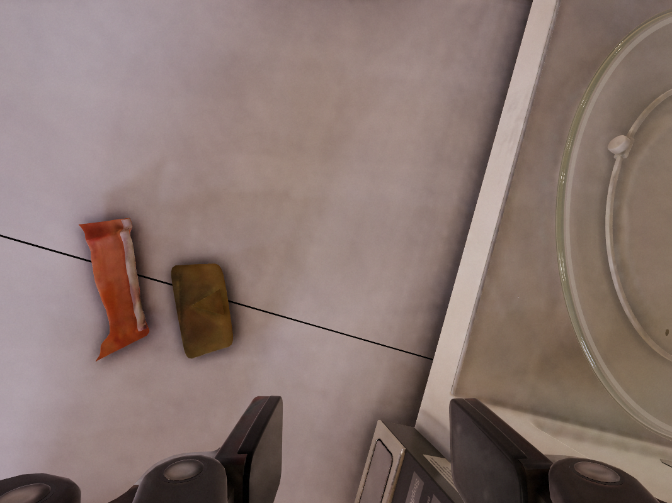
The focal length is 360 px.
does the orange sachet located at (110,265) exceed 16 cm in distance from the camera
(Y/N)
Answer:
Y
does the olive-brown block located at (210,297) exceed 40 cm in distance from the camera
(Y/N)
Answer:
N
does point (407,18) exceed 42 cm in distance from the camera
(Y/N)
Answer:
N
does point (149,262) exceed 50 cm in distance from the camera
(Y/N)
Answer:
N
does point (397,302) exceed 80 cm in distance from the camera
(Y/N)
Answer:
N
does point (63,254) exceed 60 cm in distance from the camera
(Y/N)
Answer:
N
